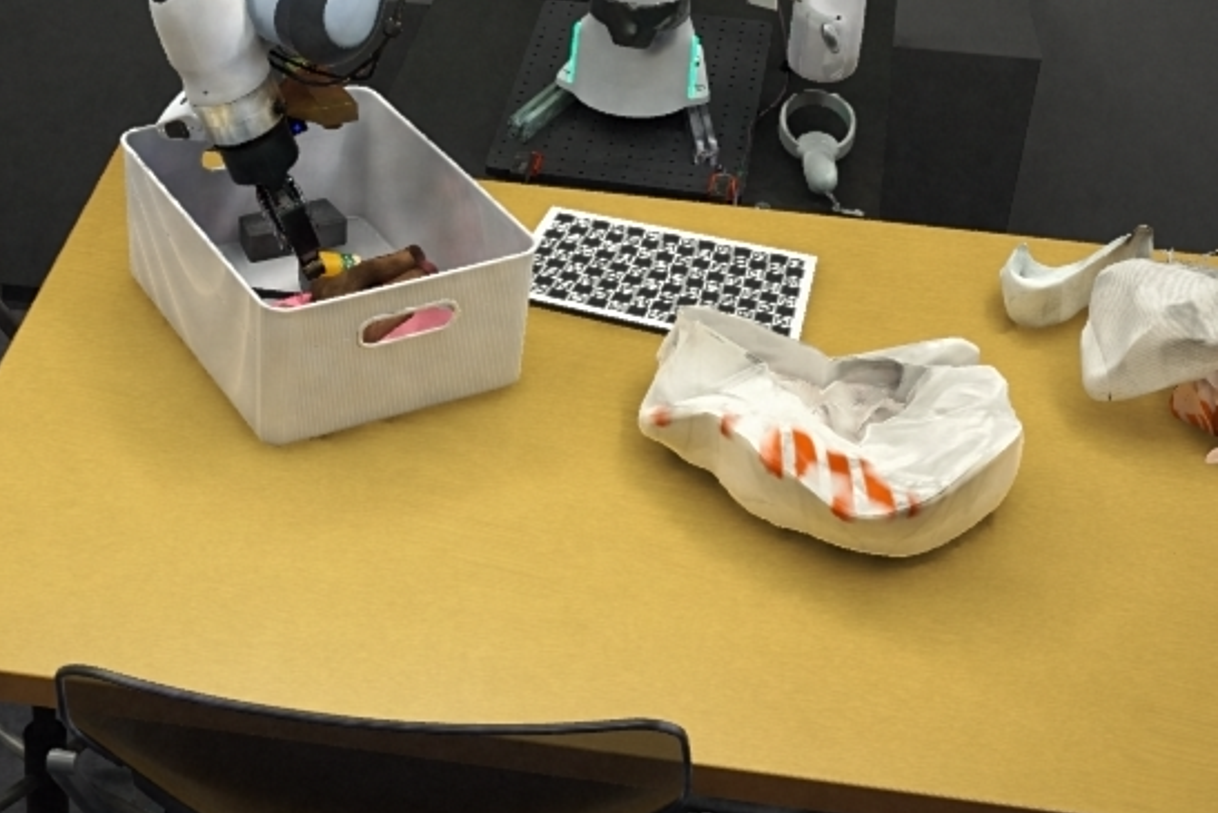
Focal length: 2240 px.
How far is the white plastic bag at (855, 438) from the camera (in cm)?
196.5
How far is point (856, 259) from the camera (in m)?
2.424
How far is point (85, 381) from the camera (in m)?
2.175
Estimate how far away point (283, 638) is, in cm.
186.0
